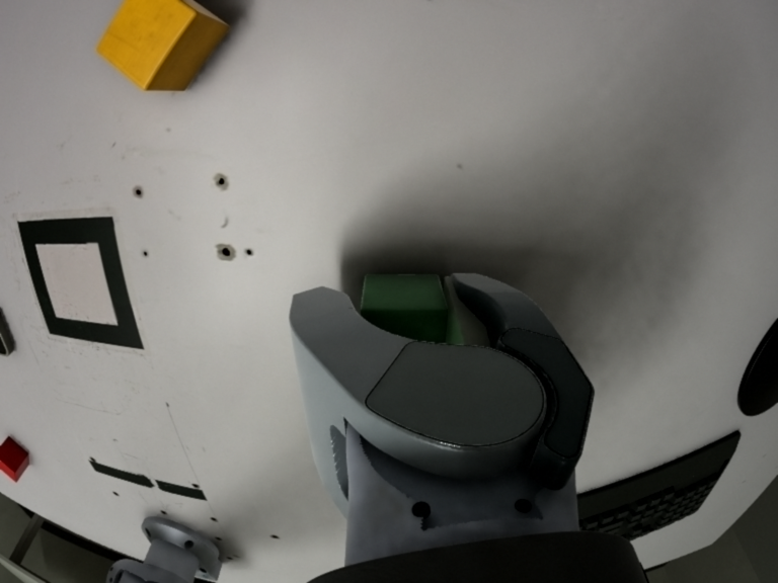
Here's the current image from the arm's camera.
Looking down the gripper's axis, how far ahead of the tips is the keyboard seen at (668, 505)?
0.3 inches
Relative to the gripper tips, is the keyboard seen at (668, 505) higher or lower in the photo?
lower
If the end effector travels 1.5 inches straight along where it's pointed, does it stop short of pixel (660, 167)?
nope
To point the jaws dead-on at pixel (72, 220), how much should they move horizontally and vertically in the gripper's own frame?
left by 8.8 inches, up by 2.5 inches
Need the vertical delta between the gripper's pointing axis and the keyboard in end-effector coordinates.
down by 10.9 inches
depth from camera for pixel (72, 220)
7.5 inches
